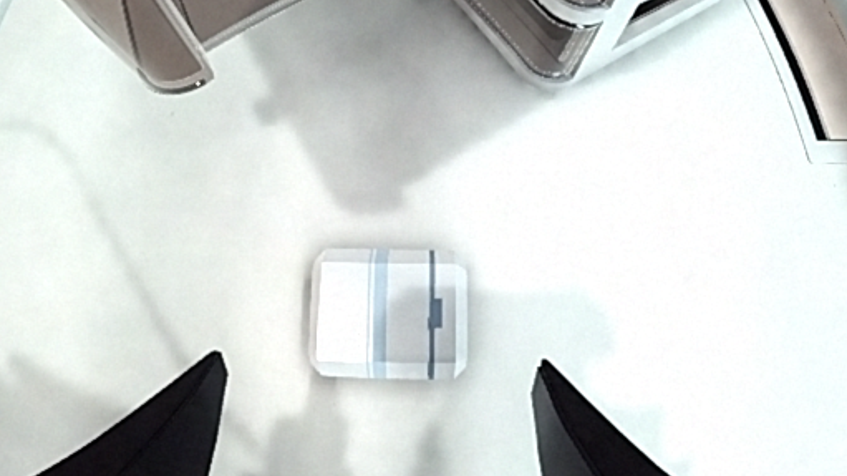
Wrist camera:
How far does the arm still need to advance before the fingertips are even with the hatch cover at (836, 75)? Answer in cm. Number only.
14.3
Need to align with the hatch cover at (836, 75): what's my horizontal and vertical correction? Answer in cm. Number only. Use signs: + is left and down.
[-29.3, -7.4]
Lateral shift needed to align the end effector with the white earphone case at (357, 310)? Answer in cm. Number only. Use signs: + is left.
1.1
point (476, 10) or point (256, 315) closer to fingers
point (256, 315)
